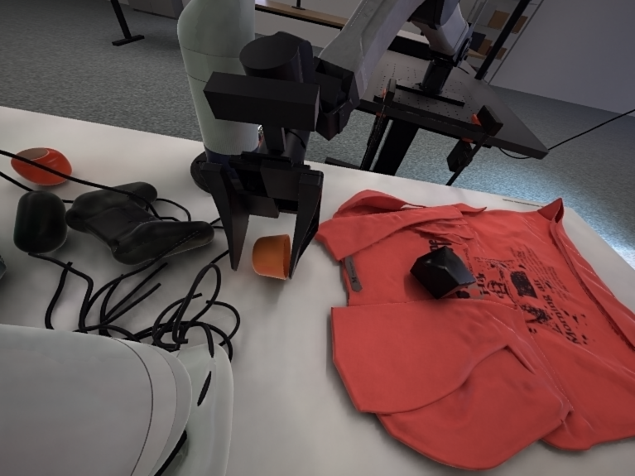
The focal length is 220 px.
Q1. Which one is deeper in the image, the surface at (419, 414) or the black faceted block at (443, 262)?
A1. the black faceted block at (443, 262)

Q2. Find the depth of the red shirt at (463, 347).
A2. About 25.4 centimeters.

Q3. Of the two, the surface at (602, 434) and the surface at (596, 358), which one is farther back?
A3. I think the surface at (596, 358).

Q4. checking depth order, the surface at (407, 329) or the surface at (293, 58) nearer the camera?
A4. That's the surface at (293, 58).

